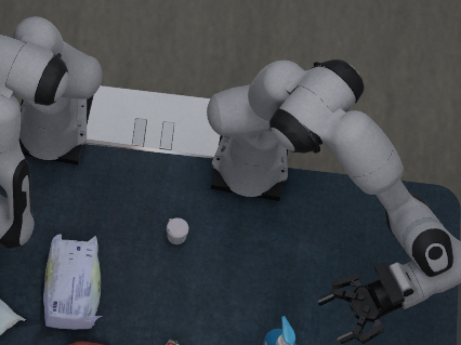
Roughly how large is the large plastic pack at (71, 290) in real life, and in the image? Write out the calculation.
Real size ≈ 20.7 cm
Edges: (70, 240), (73, 329)
Apparent size = √((73 - 70)² + (329 - 240)²) = 89 px
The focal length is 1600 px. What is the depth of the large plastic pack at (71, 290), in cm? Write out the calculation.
Depth = focal length × real size / apparent size = 1600 × 20.7 / 89 = 372.1 cm
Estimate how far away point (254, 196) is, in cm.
386.6
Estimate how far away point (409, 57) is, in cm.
492.4
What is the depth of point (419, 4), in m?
5.01
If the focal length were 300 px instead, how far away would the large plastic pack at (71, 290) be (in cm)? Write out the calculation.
Depth = focal length × real size / apparent size = 300 × 20.7 / 89 = 69.8 cm
